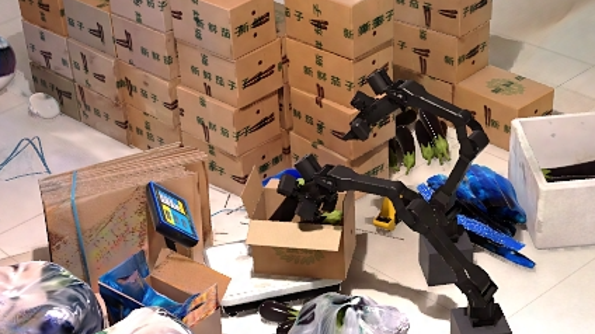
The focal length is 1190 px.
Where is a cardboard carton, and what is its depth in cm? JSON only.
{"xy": [221, 3], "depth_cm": 385.5}
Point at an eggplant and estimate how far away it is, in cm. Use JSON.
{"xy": [409, 146], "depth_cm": 434.3}
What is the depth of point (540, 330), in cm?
352.3
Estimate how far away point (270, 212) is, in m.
3.810
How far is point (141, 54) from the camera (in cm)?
431.3
